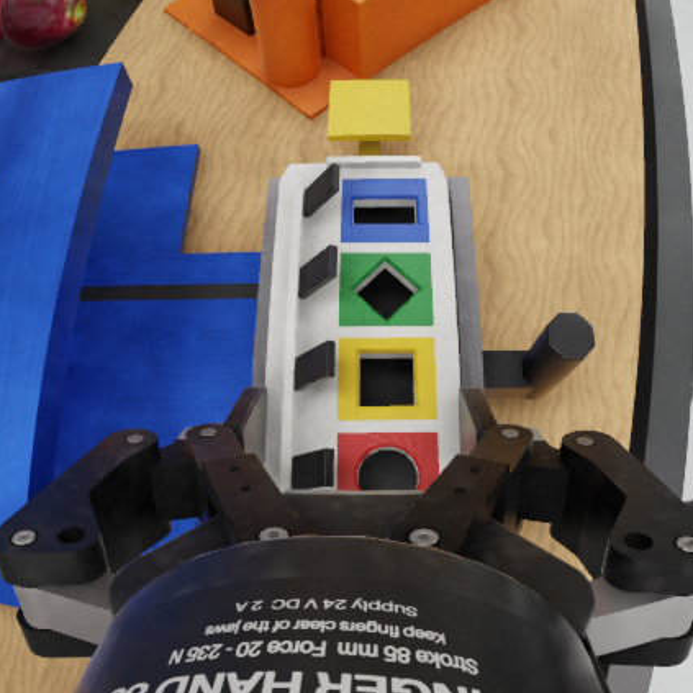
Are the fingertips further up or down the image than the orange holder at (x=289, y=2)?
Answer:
down
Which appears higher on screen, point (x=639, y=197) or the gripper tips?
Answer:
point (x=639, y=197)
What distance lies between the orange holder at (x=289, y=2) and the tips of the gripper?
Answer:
approx. 8.2 inches
